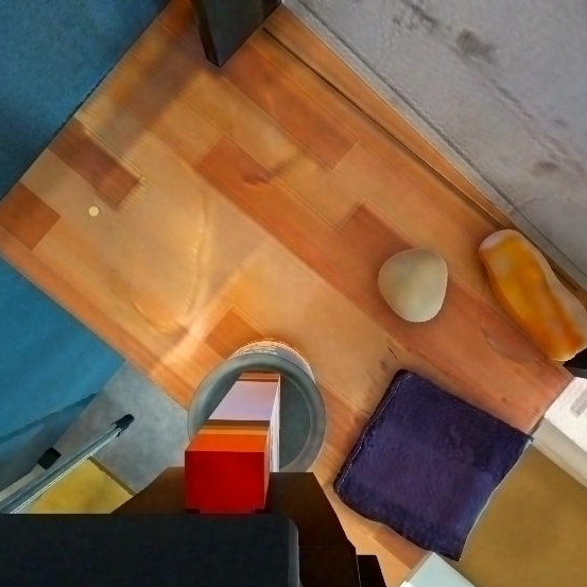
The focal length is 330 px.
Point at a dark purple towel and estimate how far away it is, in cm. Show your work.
Location: (432, 503)
Edges: (392, 529), (464, 400)
Apparent size = √((464 - 392)² + (529 - 400)²) = 148 px
Physical size ≈ 10.4 cm
Depth = focal length × physical size / apparent size = 330 × 10.4 / 148 = 23.2 cm
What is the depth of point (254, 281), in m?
0.235
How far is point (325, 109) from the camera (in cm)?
23.4
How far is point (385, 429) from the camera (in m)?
0.228
